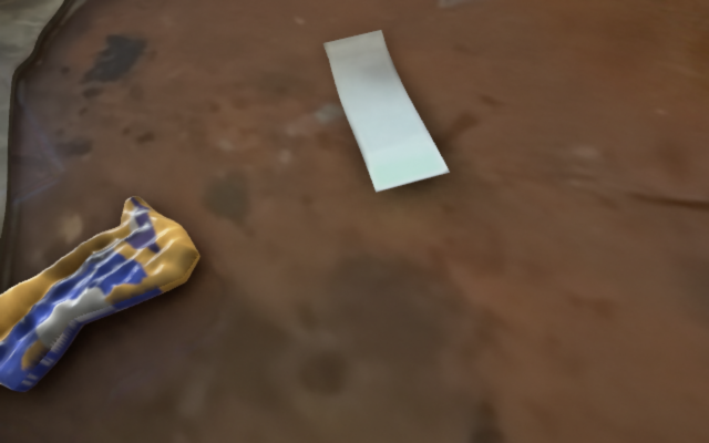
3D dist the white paper slip at pixel (394,150) to the snack wrapper at pixel (142,245) (centimetres) = 9
range to the point at (393,107) (centimetres) = 23
closer to viewer the point at (275,136) vs the point at (447,269) = point at (447,269)
the snack wrapper at pixel (142,245) camera range (centimetres) = 21
measured depth of the white paper slip at pixel (394,150) (centimetres) = 21
measured depth of the point at (308,415) (centimetres) = 18
the point at (583,156) distance from the point at (393,107) (centimetres) = 6
estimated depth of the point at (583,156) (centimetres) = 21
